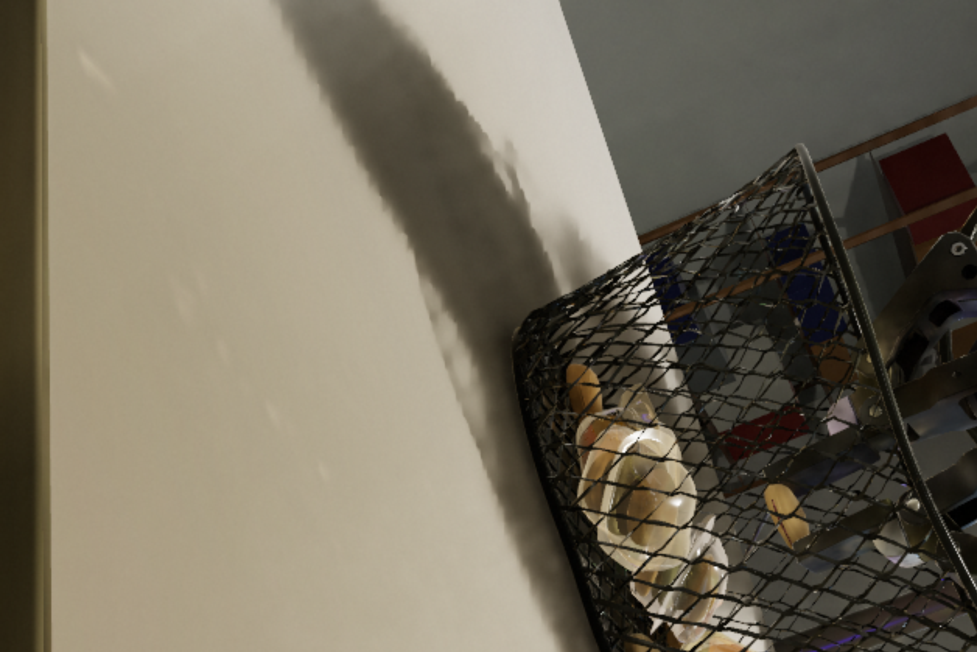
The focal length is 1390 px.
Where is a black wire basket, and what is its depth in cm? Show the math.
Pixel: (548, 349)
Edges: (575, 582), (910, 443)
Apparent span = √((910 - 575)² + (582 - 443)²) = 363 px
Physical span ≈ 10.6 cm
Depth = focal length · physical span / apparent span = 1390 · 10.6 / 363 = 40.6 cm
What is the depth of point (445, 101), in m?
0.505
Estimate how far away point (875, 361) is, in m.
0.365
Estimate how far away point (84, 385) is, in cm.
18.8
